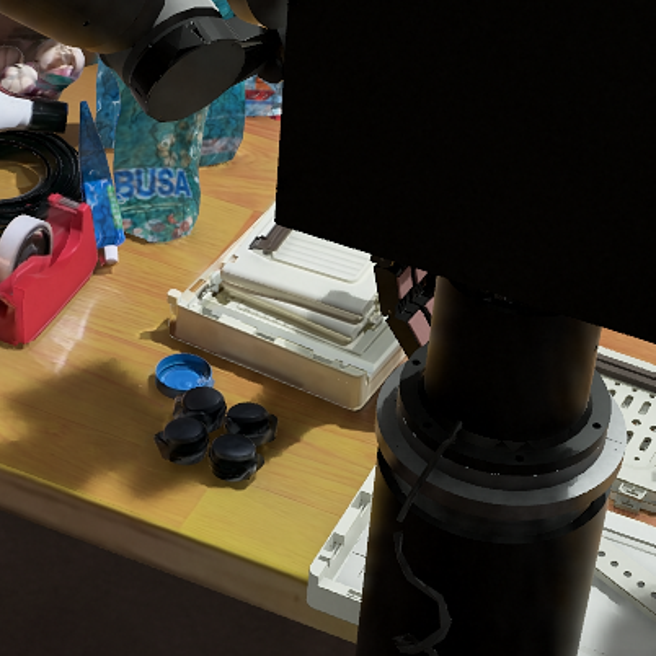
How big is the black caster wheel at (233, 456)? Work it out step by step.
True size ≈ 5.1 cm
Edges: (208, 456), (262, 456)
Size in the image = 262 − 208 = 54 px
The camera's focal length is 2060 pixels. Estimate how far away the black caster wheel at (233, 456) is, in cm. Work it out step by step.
Distance = focal length × true size ÷ size in the image = 2060 × 5.1 ÷ 54 = 194.6 cm
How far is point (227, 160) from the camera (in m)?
2.40
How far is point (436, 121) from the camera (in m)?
1.25
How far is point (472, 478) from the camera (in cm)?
140.8
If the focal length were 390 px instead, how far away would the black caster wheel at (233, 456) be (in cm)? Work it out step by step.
Distance = focal length × true size ÷ size in the image = 390 × 5.1 ÷ 54 = 36.8 cm
